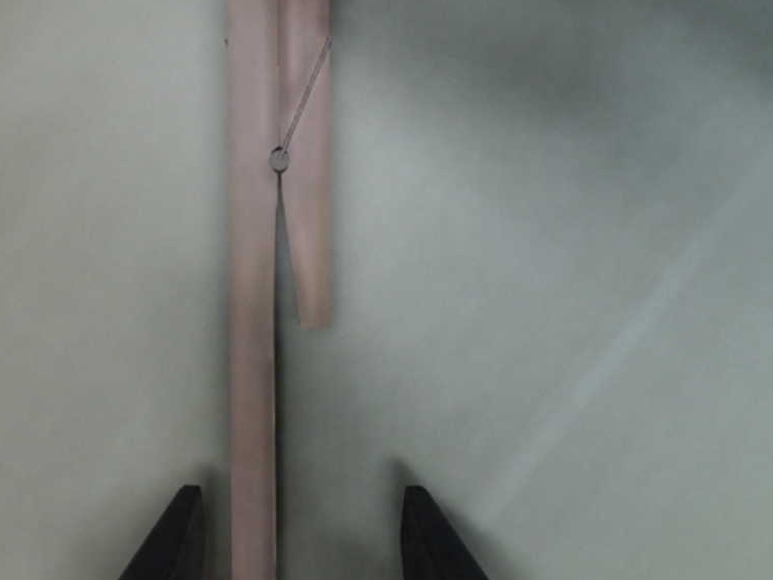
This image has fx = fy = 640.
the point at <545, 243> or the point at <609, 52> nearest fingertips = The point at <545, 243>.
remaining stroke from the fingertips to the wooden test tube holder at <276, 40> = 0.04 m.
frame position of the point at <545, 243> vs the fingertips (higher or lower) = Higher.
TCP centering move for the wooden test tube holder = 0.00 m left; 0.07 m up.
